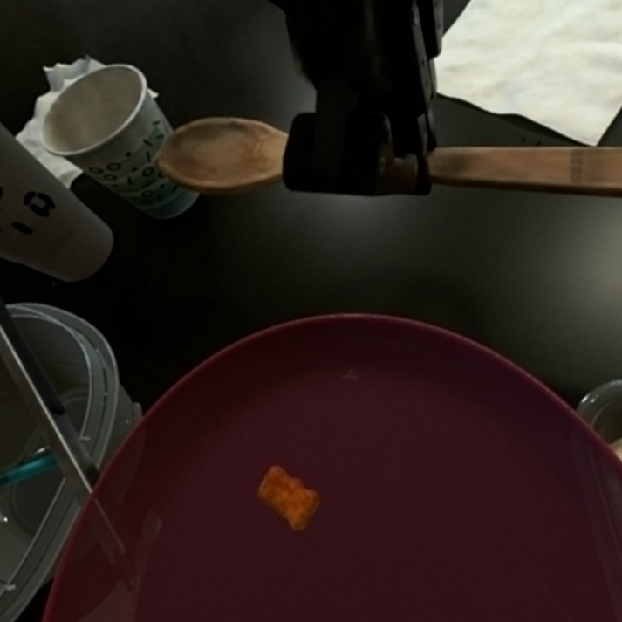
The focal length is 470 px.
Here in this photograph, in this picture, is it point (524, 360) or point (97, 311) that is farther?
point (97, 311)

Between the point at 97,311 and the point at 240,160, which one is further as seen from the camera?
the point at 97,311

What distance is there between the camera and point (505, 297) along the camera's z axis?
310 mm

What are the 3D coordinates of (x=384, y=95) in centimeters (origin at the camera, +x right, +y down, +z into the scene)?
(2.3, -6.7, 13.7)

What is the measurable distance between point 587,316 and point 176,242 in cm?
31.4

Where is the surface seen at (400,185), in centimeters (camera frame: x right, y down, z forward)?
(2.9, -4.1, 14.6)

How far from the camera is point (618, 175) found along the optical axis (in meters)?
0.180

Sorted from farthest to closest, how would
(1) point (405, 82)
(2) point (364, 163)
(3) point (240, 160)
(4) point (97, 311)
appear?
(4) point (97, 311), (3) point (240, 160), (1) point (405, 82), (2) point (364, 163)

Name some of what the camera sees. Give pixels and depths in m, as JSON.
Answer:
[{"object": "flat white napkin", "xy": [503, 63], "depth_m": 0.367}, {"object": "patterned paper cup", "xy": [120, 128], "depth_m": 0.310}]

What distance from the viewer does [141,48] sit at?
0.535 meters

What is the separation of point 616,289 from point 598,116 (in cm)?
13.6

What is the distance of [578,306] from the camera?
29.5 centimetres

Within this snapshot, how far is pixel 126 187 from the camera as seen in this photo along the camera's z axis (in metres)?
0.364

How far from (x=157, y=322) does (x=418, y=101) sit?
0.968 feet

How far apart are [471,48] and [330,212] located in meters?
0.197

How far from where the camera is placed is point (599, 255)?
30.0 cm

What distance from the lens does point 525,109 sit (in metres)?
0.339

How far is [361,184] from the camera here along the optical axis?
120 mm
